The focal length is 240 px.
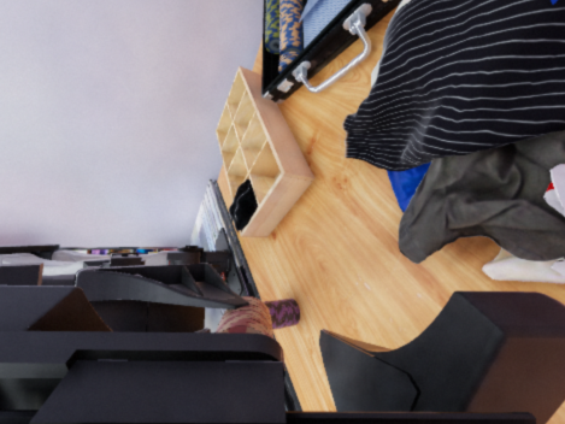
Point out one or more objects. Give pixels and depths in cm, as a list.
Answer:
- dark grey cloth (512, 186): 14.2 cm
- black striped garment (466, 52): 14.1 cm
- wooden compartment box (246, 113): 48.5 cm

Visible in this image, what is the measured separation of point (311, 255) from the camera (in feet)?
1.137

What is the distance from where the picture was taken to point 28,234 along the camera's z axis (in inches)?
25.73

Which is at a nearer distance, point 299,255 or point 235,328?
point 235,328

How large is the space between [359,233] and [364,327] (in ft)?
0.336

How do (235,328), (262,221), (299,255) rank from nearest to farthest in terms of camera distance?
(235,328)
(299,255)
(262,221)

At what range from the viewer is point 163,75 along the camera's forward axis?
55.3cm

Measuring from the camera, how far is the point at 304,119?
38.3 cm

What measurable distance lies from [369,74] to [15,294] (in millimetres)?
336

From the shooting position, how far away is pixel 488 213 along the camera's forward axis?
0.145 meters

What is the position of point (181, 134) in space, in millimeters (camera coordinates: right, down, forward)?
(-287, -217, 655)

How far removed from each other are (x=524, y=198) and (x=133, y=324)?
274 mm

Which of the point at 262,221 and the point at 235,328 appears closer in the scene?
the point at 235,328

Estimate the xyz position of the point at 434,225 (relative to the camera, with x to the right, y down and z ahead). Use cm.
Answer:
(10.4, 1.0, 17.5)

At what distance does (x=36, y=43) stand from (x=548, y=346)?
738 mm

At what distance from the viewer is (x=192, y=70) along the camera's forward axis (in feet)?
1.874

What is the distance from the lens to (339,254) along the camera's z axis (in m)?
0.305

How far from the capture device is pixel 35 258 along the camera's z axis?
0.368m
